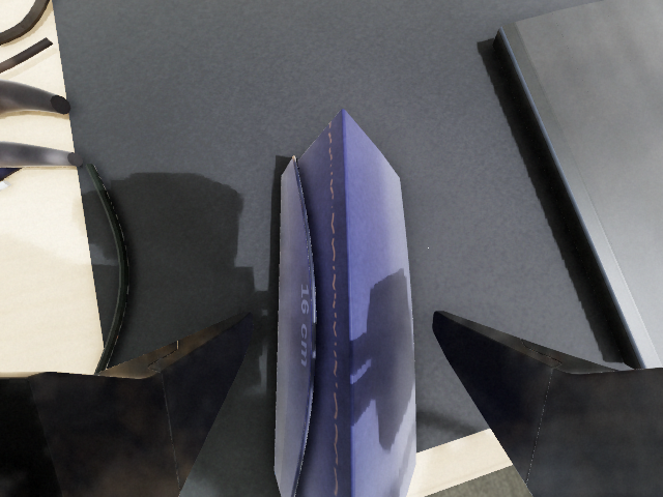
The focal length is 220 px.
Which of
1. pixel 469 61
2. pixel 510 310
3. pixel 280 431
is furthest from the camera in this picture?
pixel 469 61

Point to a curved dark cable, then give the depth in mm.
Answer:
[119,233], 126 mm

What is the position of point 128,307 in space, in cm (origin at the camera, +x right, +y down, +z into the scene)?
(-11.4, 3.3, 12.4)

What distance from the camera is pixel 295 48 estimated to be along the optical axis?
14.8 centimetres

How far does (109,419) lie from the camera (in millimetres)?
42

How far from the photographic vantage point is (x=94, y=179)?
0.128 meters

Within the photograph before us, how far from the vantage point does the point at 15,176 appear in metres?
0.135

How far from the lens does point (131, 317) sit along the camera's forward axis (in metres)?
0.123

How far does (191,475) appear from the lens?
11.4cm

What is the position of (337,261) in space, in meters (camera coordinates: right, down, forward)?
(0.002, 0.005, 0.079)

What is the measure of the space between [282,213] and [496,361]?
0.375 feet

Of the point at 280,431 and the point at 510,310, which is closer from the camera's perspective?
the point at 280,431

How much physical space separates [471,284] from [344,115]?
0.385 ft

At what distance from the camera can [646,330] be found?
117 mm

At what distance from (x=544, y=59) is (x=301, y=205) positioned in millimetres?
179

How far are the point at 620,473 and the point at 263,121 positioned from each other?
0.617ft

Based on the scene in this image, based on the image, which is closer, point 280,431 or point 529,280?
point 280,431

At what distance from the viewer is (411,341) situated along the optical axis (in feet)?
0.401
